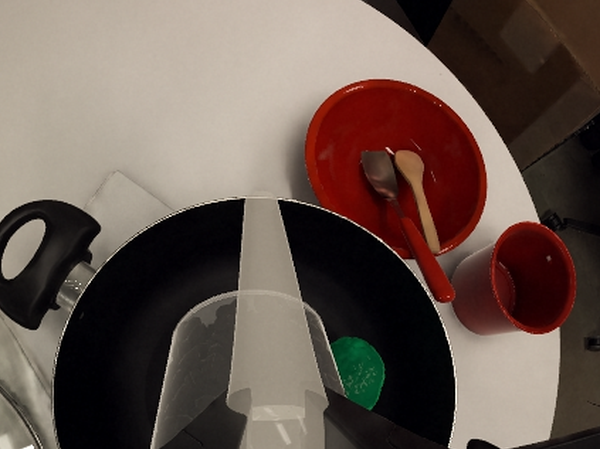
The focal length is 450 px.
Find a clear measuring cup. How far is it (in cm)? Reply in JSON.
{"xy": [263, 378], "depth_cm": 8.4}
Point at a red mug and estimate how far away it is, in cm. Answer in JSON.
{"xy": [498, 302], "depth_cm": 28.8}
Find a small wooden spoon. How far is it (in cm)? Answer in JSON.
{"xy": [414, 173], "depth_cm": 37.1}
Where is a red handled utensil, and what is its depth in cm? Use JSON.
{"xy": [376, 172], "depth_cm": 38.7}
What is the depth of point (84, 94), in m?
0.404
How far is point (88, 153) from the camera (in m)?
0.387
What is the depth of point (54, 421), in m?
0.224
